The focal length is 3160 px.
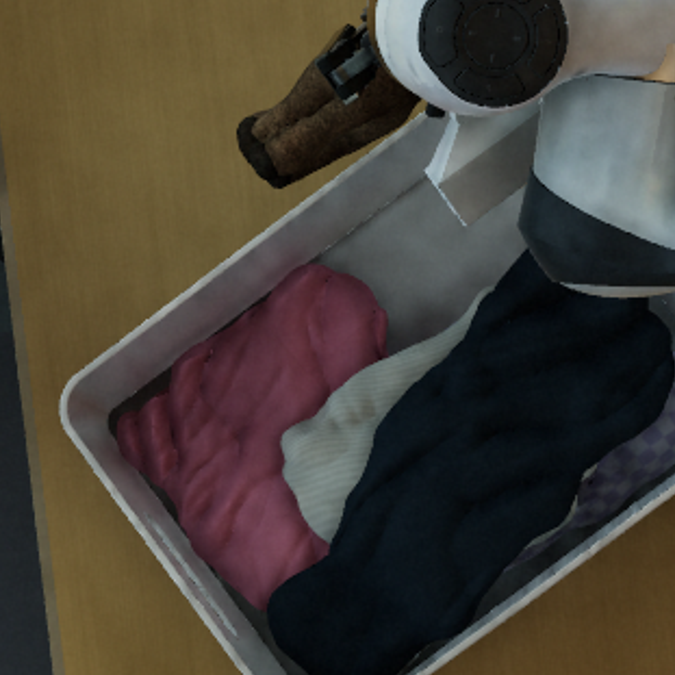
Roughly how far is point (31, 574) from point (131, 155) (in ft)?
2.59

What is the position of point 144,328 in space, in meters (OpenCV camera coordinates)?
(-0.125, -0.006, 2.037)

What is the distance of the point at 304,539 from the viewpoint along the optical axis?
2122 millimetres

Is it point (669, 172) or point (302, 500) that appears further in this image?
point (302, 500)

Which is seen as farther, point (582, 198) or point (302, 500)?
point (302, 500)

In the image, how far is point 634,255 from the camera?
61.94 inches

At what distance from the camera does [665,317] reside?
2176 mm

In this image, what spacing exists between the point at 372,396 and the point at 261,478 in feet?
0.32

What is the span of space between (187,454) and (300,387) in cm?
8.9

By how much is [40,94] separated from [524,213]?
0.69 metres

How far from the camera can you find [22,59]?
2223 millimetres

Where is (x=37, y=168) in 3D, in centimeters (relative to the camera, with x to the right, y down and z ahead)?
(-21.0, -11.9, 221.5)

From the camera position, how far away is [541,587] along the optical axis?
2006 millimetres

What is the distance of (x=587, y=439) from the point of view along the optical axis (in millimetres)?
2063

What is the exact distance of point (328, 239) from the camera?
2.17 m

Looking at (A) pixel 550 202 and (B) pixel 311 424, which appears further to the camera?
(B) pixel 311 424

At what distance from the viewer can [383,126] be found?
6.527 feet

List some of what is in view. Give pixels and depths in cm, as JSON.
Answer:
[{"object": "dark navy cloth", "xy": [515, 437], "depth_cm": 206.5}]
